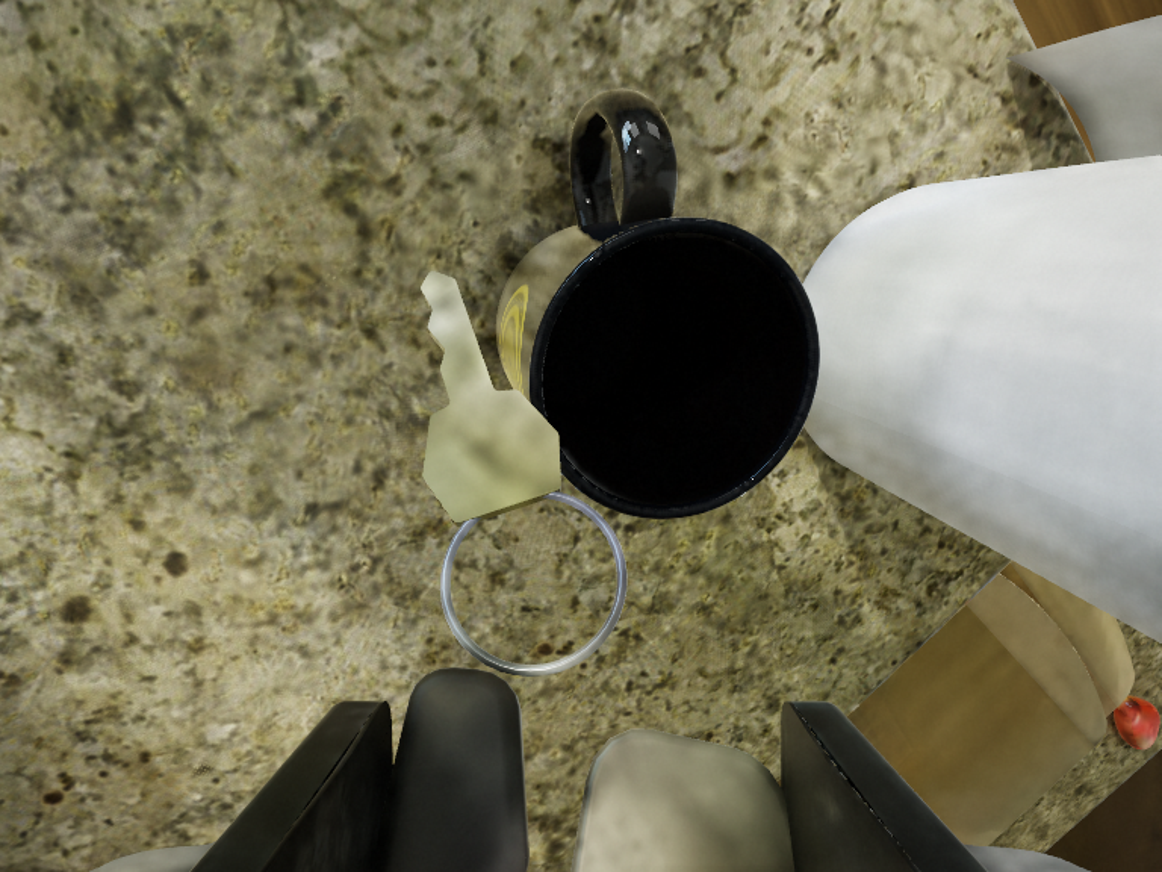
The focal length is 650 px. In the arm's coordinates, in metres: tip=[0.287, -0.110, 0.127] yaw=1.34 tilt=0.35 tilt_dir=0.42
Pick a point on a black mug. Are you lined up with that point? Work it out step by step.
Black mug: pixel (699, 353)
Where the gripper would land: (483, 409)
Error right in the image ≈ 0.085 m
Error up in the image ≈ 0.024 m
Image right, in the arm's axes = (cos(yaw), sin(yaw)) = (cos(1.34), sin(1.34)) = (0.229, 0.973)
Image up, in the arm's axes = (-sin(yaw), cos(yaw)) = (-0.973, 0.229)
Move = error right × image right + error up × image up = 0.085 × (0.229, 0.973) + 0.024 × (-0.973, 0.229) = (-0.004, 0.088) m
Goal = tip + move = (0.287, -0.110) + (-0.004, 0.088) = (0.283, -0.022) m
Distance to move = √((-0.004)² + 0.088²) = 0.088 m
Lined up (within 0.02 m)? 0.088 ≥ 0.02, so no
